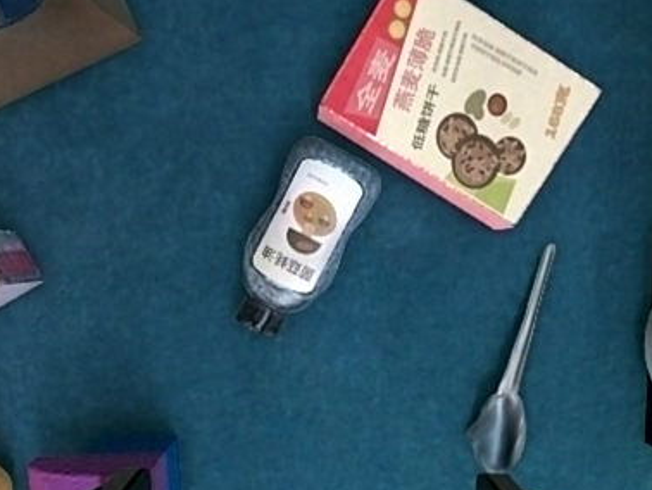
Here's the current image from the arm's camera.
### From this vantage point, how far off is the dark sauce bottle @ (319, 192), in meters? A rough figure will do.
0.39m

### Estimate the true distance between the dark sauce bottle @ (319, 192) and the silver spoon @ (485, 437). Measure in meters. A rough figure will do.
0.23m

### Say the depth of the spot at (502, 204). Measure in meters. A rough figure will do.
0.40m

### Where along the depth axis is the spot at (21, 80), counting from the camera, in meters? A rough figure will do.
0.40m

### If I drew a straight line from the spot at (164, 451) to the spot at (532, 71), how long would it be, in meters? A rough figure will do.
0.37m

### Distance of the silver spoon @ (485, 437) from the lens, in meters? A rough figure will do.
0.42m

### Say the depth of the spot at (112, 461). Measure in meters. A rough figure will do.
0.36m

